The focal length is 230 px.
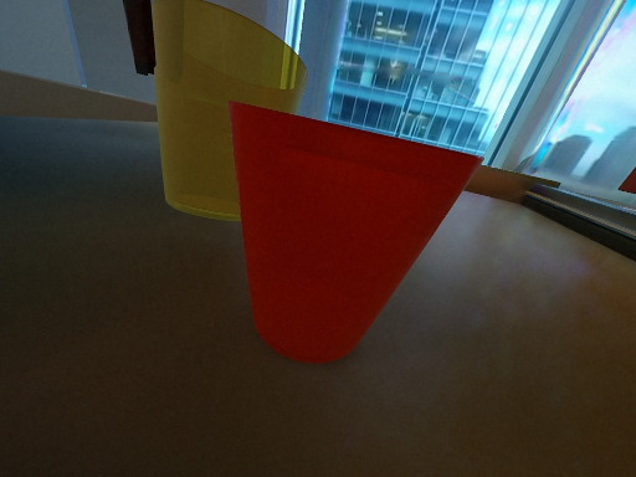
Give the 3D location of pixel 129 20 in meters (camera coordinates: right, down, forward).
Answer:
(-0.075, -0.087, 0.093)

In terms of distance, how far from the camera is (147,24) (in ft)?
0.318

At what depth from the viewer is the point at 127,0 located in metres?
0.091

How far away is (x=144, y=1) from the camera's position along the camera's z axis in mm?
95

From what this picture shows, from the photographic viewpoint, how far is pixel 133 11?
0.306 ft

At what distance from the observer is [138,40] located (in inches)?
3.79

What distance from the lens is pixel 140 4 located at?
94 millimetres

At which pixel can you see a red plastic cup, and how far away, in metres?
(323, 179), 0.049 metres

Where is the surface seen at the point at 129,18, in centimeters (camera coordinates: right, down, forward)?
(-7.5, -8.7, 9.3)

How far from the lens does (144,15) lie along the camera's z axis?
96 millimetres

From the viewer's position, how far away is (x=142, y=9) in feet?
0.310
